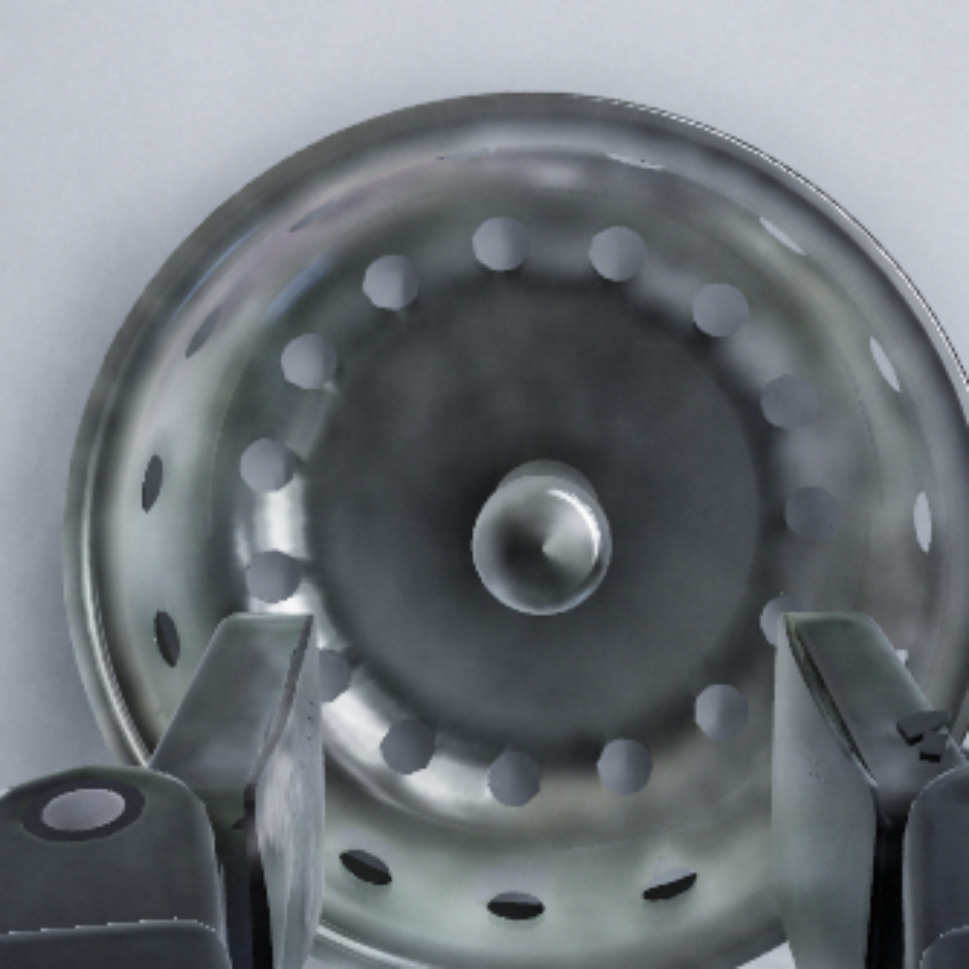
<question>Specify the displacement of the fingertips to the sink drain strainer located at (456, 497), resolved along the gripper's left-right, up-down and forward-back axes.</question>
<answer>0.007 meters left, 0.004 meters up and 0.054 meters forward</answer>
<question>How much left-right adjustment before the fingers are lined up with the point at (53, 311)?</question>
<answer>0.048 meters left</answer>
<question>gripper axis vs the point at (387, 152): inside 0.03 meters? Answer yes or no.</question>
<answer>no</answer>
